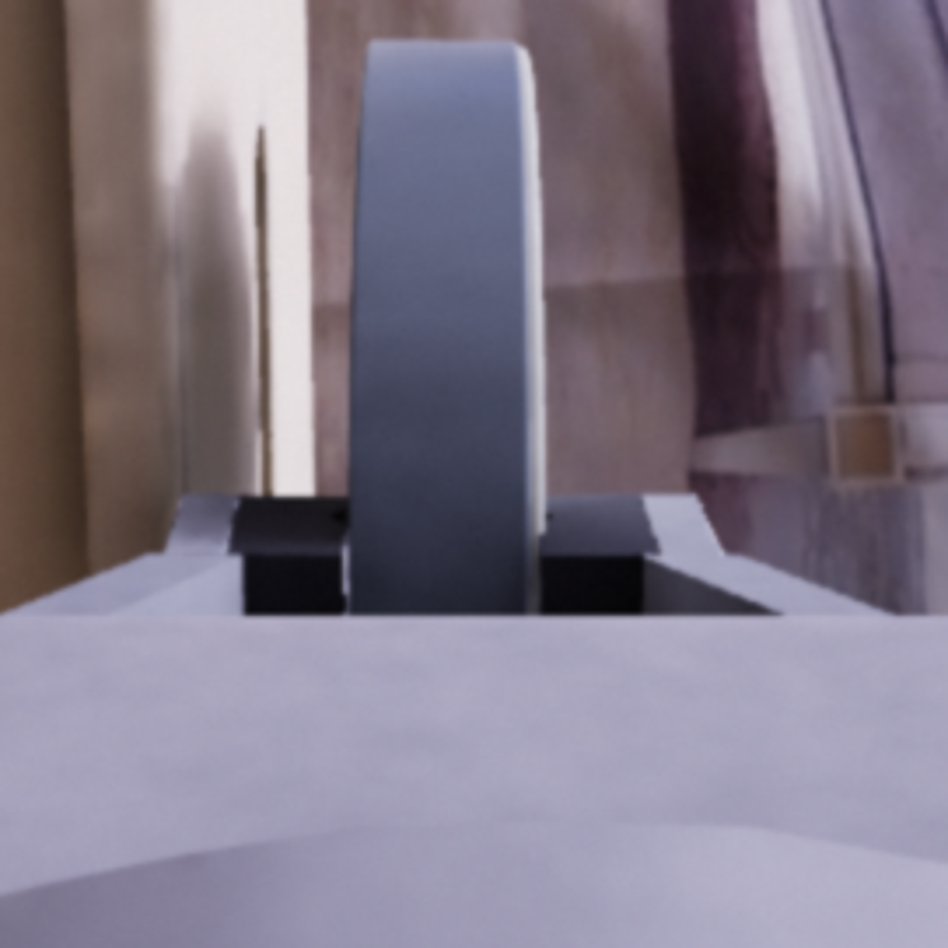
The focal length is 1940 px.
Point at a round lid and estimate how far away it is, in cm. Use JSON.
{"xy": [463, 498], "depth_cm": 15.8}
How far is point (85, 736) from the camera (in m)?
0.103
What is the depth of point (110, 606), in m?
0.140
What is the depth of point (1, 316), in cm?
18.6
